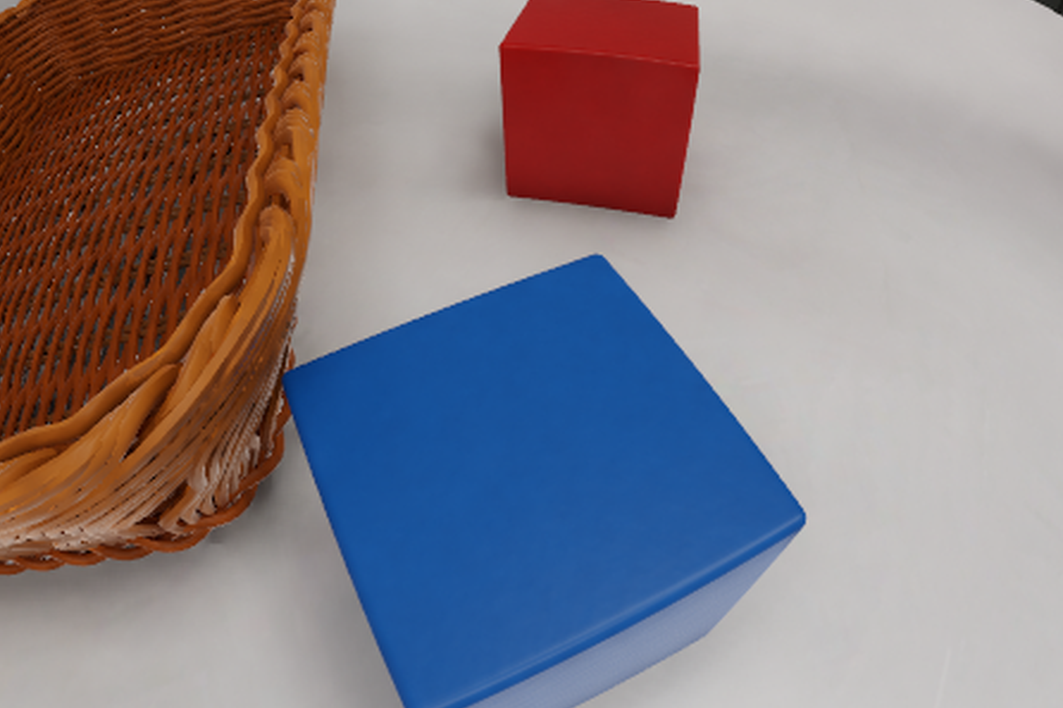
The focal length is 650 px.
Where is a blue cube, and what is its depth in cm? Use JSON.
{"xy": [506, 523], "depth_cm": 6.9}
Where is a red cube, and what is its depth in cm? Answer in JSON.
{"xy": [618, 151], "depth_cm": 15.4}
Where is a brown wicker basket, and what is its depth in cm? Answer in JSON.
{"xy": [170, 449], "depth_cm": 6.7}
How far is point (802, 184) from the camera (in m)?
0.178
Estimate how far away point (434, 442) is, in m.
0.074
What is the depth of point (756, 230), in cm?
16.6
